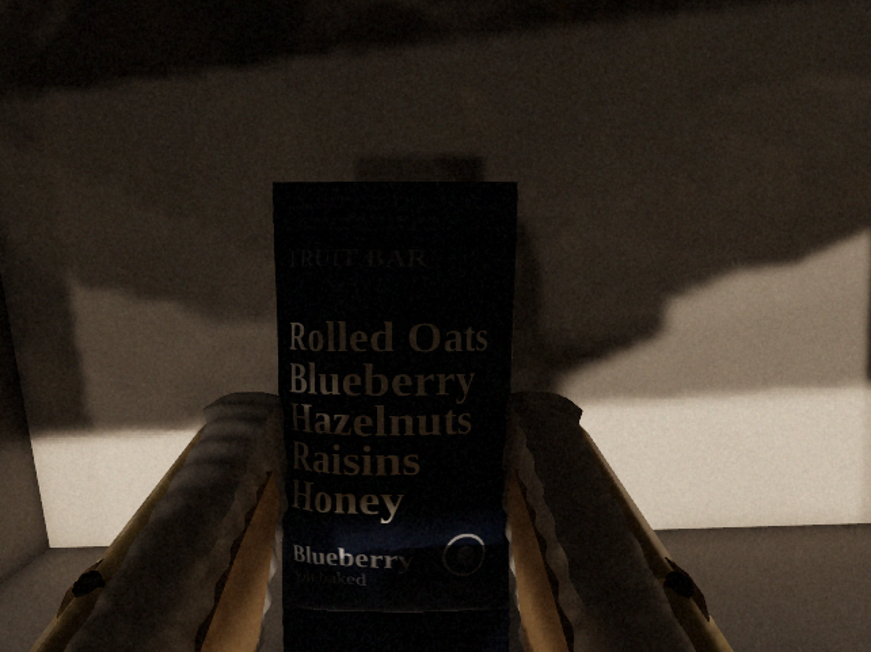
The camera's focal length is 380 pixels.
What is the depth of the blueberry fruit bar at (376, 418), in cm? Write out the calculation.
Physical span: about 5.4 cm
Endpoints: (283, 418), (506, 418)
Span in pixels = 506 - 283 = 223 px
Depth = focal length * physical span / span in pixels = 380 * 5.4 / 223 = 9.2 cm
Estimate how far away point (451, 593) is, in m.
0.10
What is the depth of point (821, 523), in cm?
20.4
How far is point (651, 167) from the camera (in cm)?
19.2
